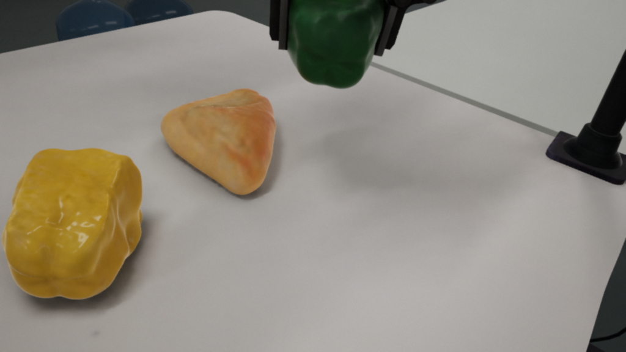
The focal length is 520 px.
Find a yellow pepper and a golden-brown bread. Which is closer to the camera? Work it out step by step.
Yellow pepper: pixel (79, 198), depth ≈ 28.7 cm
Golden-brown bread: pixel (236, 118), depth ≈ 41.7 cm
Depths: 28.7 < 41.7
Closer to the camera: yellow pepper
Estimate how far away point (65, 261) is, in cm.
26.8
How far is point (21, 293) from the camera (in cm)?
29.2
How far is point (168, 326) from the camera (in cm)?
28.6
